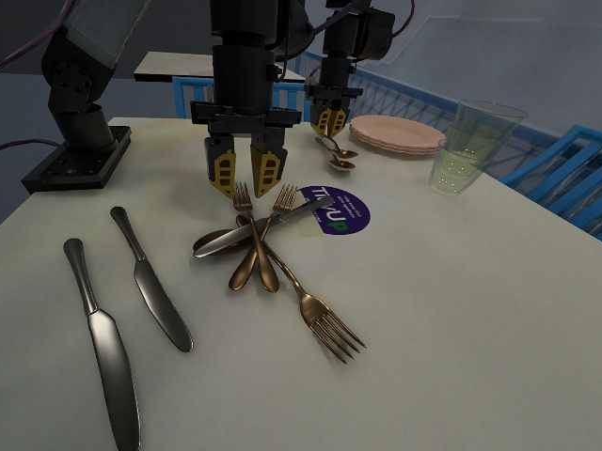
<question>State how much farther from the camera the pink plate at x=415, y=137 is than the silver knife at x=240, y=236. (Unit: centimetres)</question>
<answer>The difference in camera distance, the pink plate at x=415, y=137 minus the silver knife at x=240, y=236, is 36.0 cm.</answer>
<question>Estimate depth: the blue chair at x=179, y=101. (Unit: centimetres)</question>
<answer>Relative to the camera, the blue chair at x=179, y=101 sits at a depth of 70.3 cm.</answer>
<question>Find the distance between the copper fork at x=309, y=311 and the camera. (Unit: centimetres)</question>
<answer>The z-distance from the camera to the copper fork at x=309, y=311 is 22.3 cm.</answer>
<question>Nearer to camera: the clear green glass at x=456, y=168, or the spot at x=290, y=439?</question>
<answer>Of the clear green glass at x=456, y=168 and the spot at x=290, y=439, nearest the camera position is the spot at x=290, y=439.</answer>
